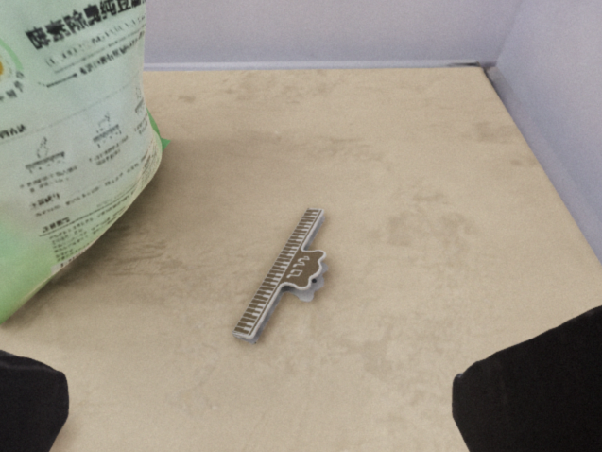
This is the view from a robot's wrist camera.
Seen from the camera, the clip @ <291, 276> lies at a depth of 36 centimeters.
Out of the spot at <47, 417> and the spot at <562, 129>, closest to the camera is the spot at <47, 417>.
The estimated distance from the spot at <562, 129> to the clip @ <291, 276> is 38 centimeters.
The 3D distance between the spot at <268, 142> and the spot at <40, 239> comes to 27 centimeters.
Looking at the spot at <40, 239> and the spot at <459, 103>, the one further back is the spot at <459, 103>.
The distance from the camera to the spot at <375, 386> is 32 centimeters.
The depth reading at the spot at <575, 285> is 38 centimeters.
